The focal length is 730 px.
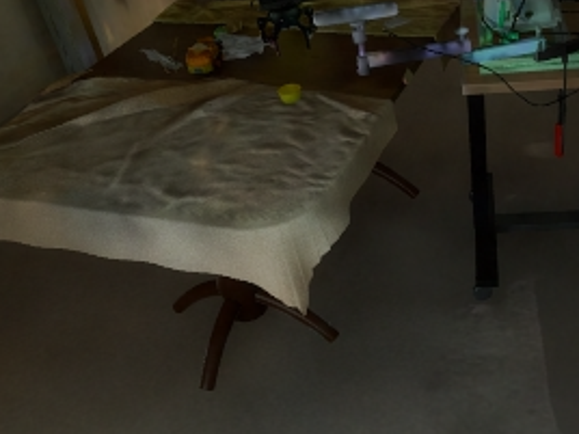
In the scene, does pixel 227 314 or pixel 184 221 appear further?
pixel 227 314

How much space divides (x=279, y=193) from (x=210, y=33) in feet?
3.344

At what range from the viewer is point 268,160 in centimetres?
174.3

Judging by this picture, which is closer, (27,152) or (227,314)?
(27,152)

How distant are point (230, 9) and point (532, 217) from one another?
1.246 metres

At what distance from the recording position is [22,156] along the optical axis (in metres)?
1.991

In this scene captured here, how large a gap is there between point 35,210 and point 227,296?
66.8 centimetres

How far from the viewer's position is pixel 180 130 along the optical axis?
1941 mm

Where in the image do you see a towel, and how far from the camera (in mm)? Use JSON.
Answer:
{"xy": [262, 154], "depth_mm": 1773}

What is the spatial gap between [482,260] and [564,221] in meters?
0.343

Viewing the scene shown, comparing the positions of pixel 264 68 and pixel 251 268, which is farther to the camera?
pixel 264 68

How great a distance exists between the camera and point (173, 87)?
207.7 centimetres

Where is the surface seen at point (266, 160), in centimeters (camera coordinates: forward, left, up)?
(174.5, 4.7, 13.1)

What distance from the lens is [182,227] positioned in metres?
1.616

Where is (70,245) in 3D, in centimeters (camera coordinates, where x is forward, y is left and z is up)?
(183.3, 49.6, -6.5)

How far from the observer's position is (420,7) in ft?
7.619

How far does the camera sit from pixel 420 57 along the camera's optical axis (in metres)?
1.570

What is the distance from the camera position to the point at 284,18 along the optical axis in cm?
185.6
